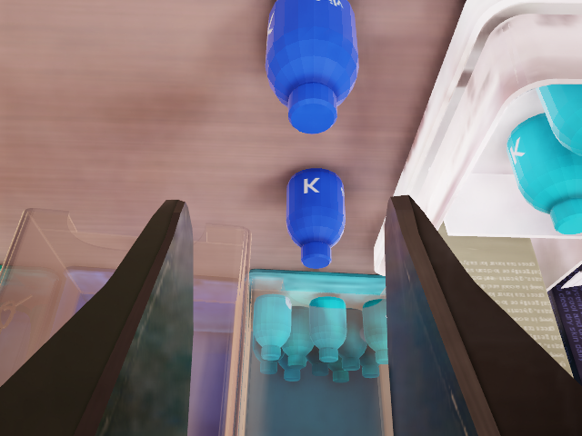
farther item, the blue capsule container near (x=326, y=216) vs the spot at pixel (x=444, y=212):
The blue capsule container near (x=326, y=216).
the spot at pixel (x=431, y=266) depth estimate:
3.2 inches.
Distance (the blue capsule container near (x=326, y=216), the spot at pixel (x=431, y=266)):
4.3 inches.
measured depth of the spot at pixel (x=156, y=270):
3.2 inches.
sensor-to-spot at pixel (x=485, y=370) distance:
2.5 inches.
